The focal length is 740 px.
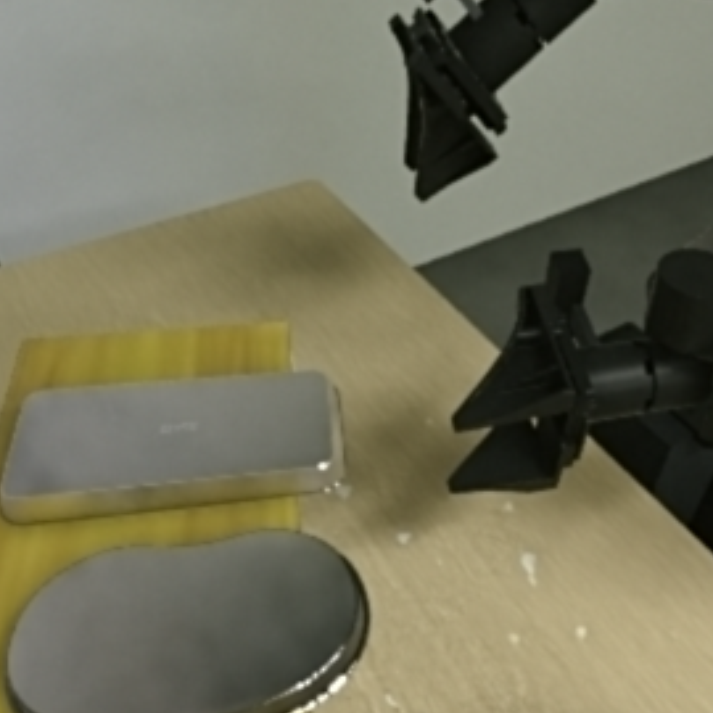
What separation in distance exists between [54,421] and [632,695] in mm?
478

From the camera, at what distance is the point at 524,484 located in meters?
0.53

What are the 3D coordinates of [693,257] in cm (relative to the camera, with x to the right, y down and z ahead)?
(23.5, -6.9, 48.5)

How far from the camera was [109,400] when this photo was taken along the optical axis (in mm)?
560

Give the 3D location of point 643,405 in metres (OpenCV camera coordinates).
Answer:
(0.212, 0.036, 0.511)

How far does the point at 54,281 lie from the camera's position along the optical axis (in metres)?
0.97

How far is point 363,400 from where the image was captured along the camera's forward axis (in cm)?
80.5

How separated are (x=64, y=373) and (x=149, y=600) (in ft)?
0.77

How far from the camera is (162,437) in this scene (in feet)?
1.74

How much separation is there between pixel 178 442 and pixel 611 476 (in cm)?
42.0

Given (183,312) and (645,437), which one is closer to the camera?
(645,437)

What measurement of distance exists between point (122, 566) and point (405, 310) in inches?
20.82

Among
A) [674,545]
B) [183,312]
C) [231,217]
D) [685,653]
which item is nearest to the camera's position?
[685,653]

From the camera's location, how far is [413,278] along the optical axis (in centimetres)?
95.9

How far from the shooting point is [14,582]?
0.48 meters

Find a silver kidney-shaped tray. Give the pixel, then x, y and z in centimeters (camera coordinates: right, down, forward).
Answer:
(281, 653), at (-3.9, 16.5, 40.6)

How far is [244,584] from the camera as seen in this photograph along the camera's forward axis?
44.0cm

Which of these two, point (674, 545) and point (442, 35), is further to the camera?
point (674, 545)
